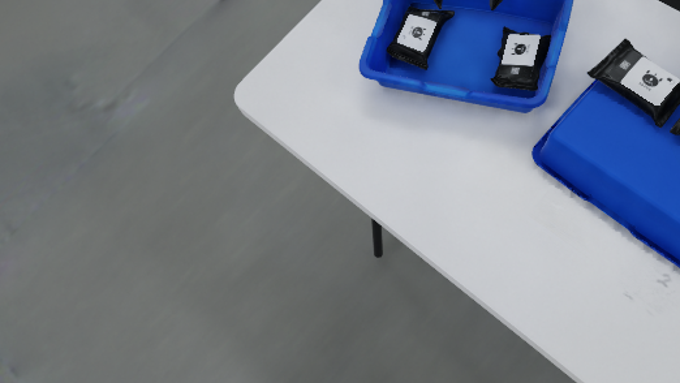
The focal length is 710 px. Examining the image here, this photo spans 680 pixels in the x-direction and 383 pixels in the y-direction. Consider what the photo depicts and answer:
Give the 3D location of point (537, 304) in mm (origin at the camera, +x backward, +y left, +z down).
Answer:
(-1074, -297, 169)

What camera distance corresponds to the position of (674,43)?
3.893 ft

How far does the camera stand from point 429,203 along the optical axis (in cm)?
117.3

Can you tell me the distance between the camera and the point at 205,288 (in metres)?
2.032

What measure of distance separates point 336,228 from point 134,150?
0.731m

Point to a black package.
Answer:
(421, 24)

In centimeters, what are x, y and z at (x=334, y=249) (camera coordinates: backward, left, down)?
(-199.2, 1.6, 16.1)

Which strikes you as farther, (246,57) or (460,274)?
(246,57)

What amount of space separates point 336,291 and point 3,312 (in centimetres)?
102.2

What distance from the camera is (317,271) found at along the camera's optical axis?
6.488 feet

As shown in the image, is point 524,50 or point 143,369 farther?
point 143,369

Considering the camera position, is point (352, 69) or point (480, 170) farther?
point (352, 69)

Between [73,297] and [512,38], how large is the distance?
4.975 ft

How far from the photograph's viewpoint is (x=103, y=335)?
2.045 m

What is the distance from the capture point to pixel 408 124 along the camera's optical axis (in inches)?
48.73

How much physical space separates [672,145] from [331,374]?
1.108m

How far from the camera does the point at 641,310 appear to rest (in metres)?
1.038

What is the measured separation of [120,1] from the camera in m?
2.533
